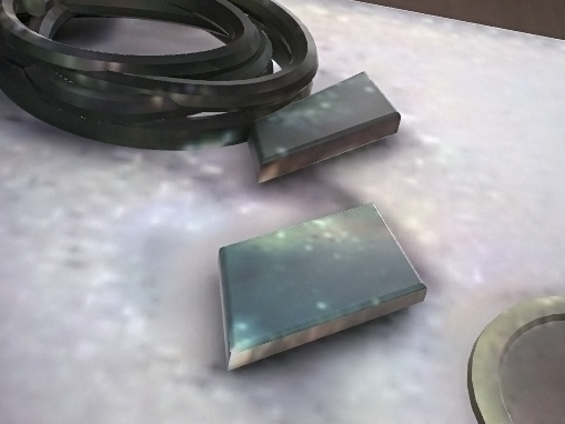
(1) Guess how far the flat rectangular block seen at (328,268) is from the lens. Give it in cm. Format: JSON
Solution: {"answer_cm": 20.3}
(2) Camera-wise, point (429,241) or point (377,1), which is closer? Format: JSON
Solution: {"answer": "point (429,241)"}
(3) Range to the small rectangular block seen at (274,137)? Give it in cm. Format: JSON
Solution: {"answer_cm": 23.3}
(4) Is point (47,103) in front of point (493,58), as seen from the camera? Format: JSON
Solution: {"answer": true}
